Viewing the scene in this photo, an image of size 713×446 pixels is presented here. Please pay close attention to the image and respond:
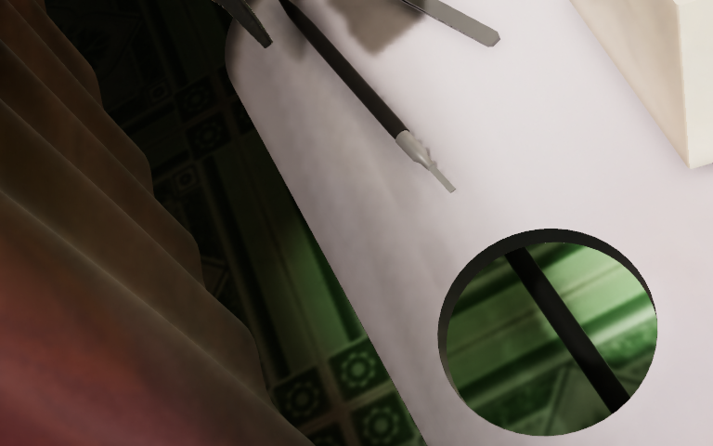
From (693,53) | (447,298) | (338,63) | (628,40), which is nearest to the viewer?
(693,53)

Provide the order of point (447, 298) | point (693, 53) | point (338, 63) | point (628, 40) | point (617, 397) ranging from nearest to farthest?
point (693, 53)
point (628, 40)
point (447, 298)
point (338, 63)
point (617, 397)

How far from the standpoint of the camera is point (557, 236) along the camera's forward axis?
377 millimetres

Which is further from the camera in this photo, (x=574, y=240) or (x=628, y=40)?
(x=574, y=240)

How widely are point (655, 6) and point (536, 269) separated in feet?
1.15

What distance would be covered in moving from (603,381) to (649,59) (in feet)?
0.97

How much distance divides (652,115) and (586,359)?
25.5cm

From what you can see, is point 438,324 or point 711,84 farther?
point 438,324

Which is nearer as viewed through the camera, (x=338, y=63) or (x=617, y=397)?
(x=338, y=63)

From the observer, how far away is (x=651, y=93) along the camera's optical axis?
0.36 metres

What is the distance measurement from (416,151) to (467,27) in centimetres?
7.0

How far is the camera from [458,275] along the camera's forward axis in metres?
0.38

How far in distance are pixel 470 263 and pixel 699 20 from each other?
138mm

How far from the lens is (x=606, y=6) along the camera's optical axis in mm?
357

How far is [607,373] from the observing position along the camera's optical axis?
22.96 inches

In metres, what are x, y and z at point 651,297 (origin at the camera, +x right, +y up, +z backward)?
(0.113, -0.029, -0.351)

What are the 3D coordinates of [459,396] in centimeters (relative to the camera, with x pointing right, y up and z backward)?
(4.0, -6.7, -35.5)

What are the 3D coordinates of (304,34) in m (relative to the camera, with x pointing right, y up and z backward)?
(-0.026, 0.093, -0.456)

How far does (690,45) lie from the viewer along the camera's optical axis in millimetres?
293

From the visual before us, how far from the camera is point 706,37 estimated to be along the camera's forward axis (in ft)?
0.95

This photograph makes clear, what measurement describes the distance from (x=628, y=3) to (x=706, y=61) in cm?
4.0

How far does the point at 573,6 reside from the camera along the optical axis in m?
0.41

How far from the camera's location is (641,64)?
1.150 ft
